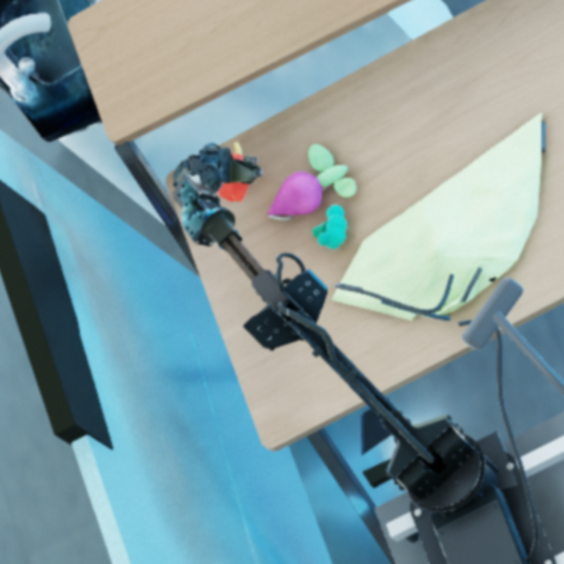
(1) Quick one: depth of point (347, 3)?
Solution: 427 centimeters.
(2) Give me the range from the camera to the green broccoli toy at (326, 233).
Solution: 426 centimeters.
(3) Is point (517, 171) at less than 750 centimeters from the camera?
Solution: Yes.
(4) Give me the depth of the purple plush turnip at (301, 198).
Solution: 428 centimeters.
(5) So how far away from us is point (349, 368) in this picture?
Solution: 396 centimeters.
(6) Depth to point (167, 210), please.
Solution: 439 centimeters.
